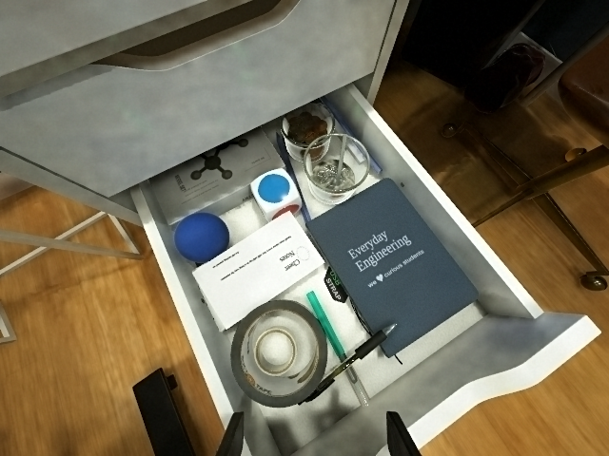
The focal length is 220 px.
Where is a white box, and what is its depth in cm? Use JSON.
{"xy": [272, 247], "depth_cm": 26.5}
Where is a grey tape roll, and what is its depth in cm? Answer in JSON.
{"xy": [307, 380], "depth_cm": 21.6}
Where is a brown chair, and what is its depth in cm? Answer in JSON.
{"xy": [591, 108], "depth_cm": 36.4}
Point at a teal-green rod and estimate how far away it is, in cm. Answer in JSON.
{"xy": [324, 323], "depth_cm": 26.4}
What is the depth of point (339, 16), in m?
0.186
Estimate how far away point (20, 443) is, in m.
0.653
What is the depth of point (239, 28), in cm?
16.6
